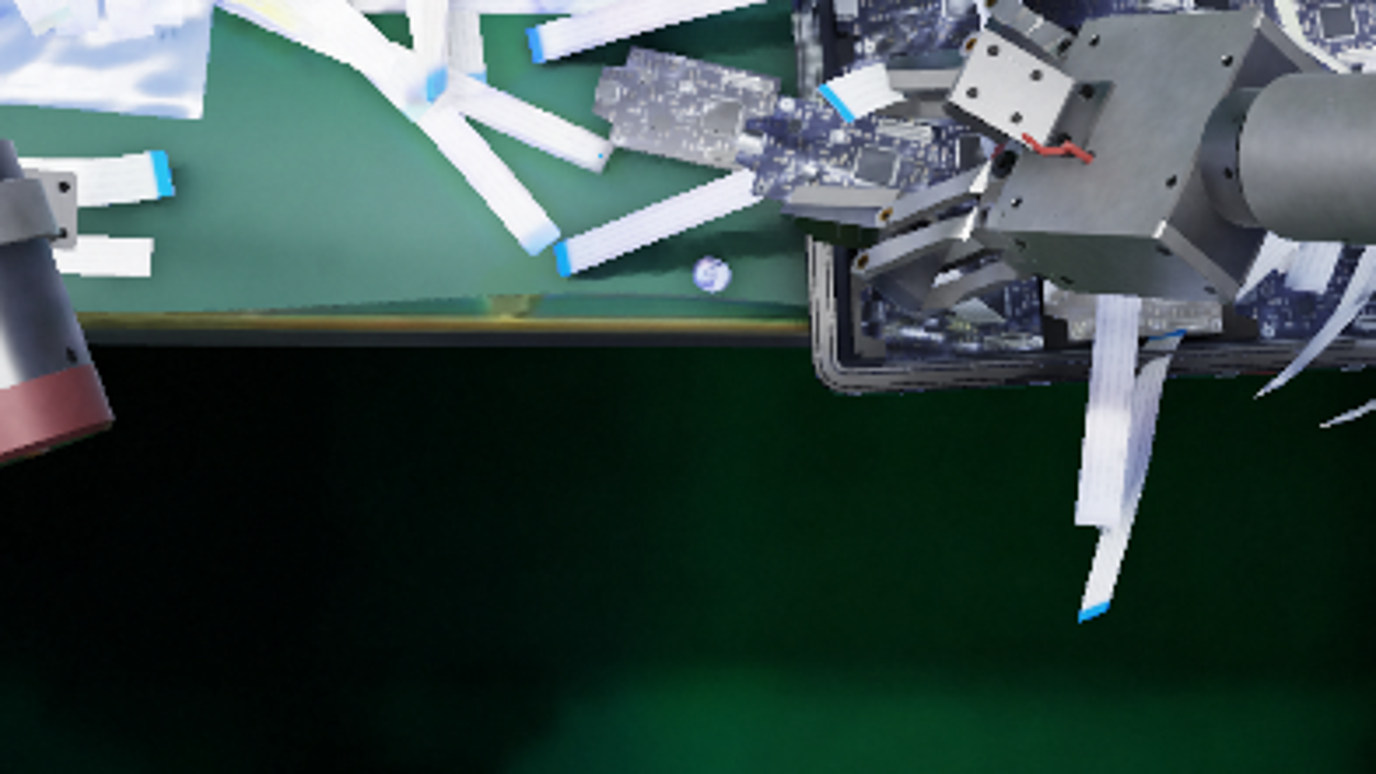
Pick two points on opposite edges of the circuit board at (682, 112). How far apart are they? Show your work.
True size ≈ 4.1 cm
Endpoints: (673, 157), (694, 59)
Size in the image = √((694 − 673)² + (157 − 59)²) = 100 px
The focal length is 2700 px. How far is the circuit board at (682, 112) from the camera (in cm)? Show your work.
Depth = focal length × true size ÷ size in the image = 2700 × 4.1 ÷ 100 = 110.7 cm
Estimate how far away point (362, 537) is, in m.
1.907
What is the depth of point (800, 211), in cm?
95.7
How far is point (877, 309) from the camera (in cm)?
107.2
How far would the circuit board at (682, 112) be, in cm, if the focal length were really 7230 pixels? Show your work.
Depth = focal length × true size ÷ size in the image = 7230 × 4.1 ÷ 100 = 296.4 cm
